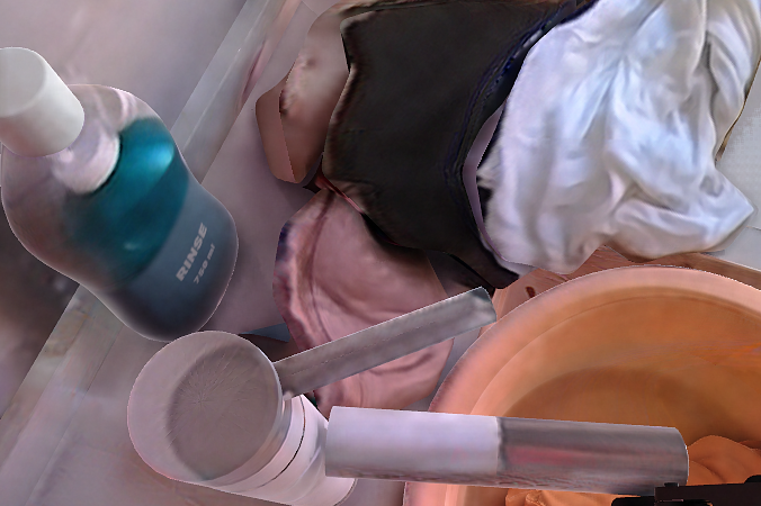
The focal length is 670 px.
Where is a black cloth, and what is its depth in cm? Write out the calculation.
Pixel: (422, 66)
Opposite edges: (417, 248), (453, 1)
Apparent span = √((453 - 417)² + (248 - 1)²) = 250 px
Real span ≈ 16.0 cm
Depth = focal length × real span / apparent span = 670 × 16.0 / 250 = 42.9 cm
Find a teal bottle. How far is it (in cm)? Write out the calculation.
Pixel: (154, 231)
Opposite edges: (59, 272), (185, 161)
Apparent span = √((185 - 59)² + (272 - 161)²) = 168 px
Real span ≈ 8.7 cm
Depth = focal length × real span / apparent span = 670 × 8.7 / 168 = 34.7 cm
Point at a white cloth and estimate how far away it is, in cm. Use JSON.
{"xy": [616, 156], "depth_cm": 43.6}
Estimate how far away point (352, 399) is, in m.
0.354
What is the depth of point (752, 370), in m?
0.468
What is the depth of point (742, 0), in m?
0.462
